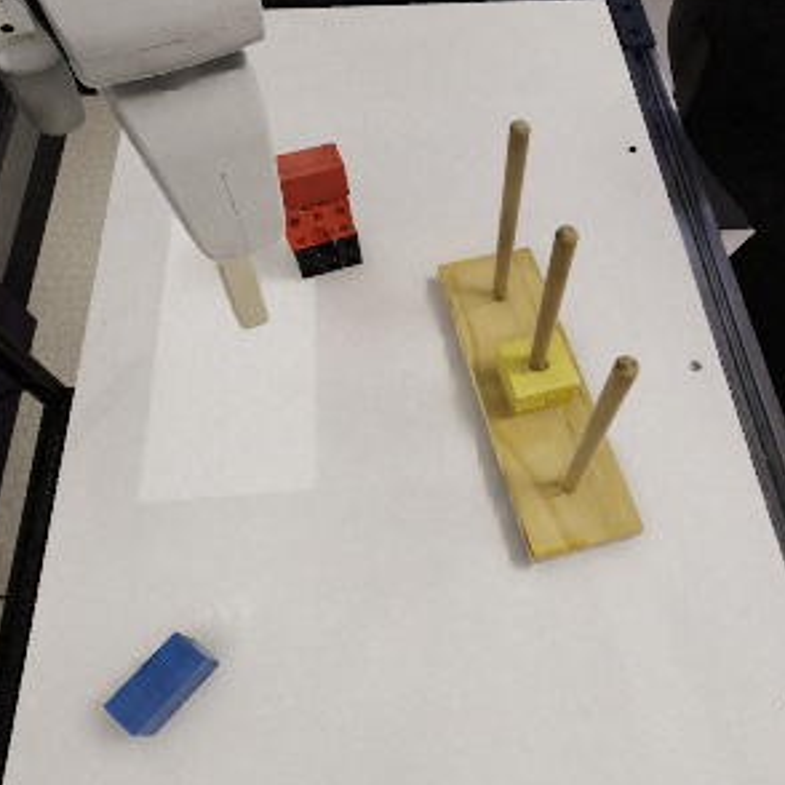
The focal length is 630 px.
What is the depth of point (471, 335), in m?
0.53
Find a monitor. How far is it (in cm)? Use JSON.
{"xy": [762, 57], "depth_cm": 69.5}
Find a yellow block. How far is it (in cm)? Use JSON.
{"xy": [519, 375], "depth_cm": 47.6}
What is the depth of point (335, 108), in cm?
66.7
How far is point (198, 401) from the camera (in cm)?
51.5
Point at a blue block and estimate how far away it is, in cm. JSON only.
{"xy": [132, 708], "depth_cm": 39.0}
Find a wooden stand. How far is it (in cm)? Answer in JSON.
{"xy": [570, 511], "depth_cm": 46.4}
